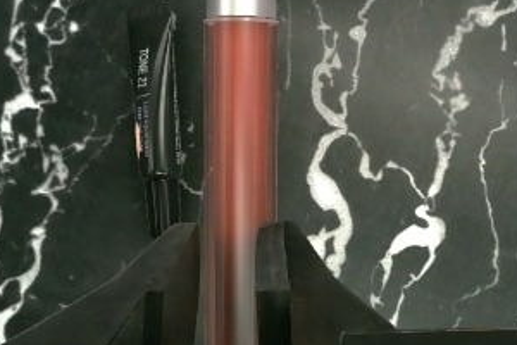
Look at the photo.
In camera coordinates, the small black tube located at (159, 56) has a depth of 29.1 centimeters.
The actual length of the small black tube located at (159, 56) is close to 7.5 centimeters.
